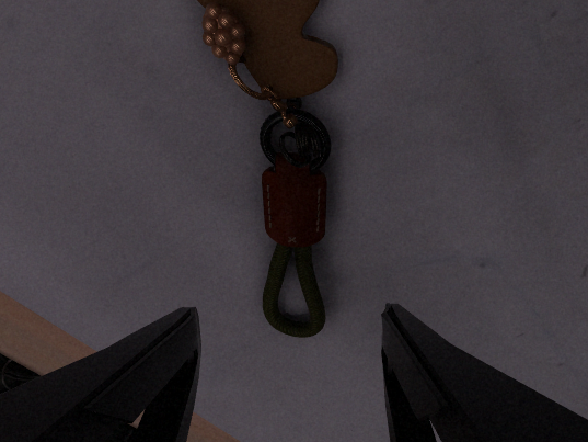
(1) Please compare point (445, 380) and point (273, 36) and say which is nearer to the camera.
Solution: Point (445, 380)
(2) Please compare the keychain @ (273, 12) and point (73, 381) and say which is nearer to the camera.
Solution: Point (73, 381)
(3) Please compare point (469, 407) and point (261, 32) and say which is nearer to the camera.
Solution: Point (469, 407)
